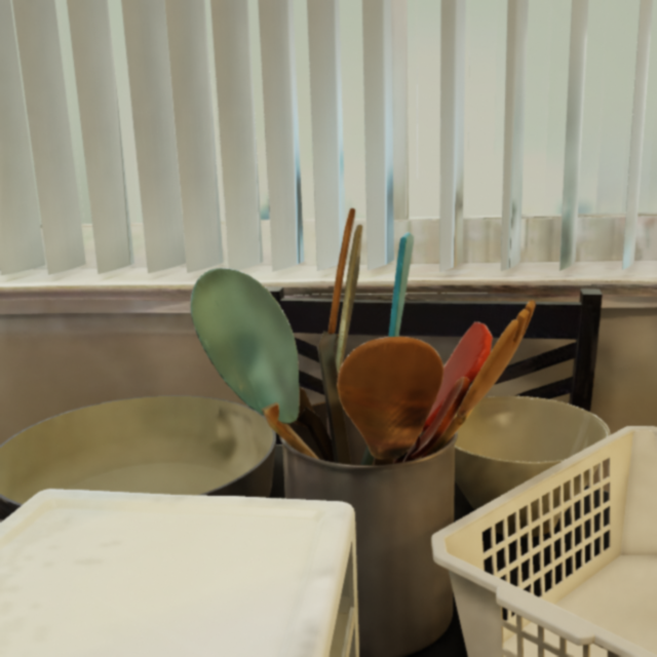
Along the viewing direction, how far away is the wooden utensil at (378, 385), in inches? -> around 18 in
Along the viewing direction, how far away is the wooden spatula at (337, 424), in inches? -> around 24 in
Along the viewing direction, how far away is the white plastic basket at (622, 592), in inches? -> around 25 in
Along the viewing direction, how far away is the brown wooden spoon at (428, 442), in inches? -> around 22 in
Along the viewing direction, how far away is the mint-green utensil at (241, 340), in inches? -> around 22 in
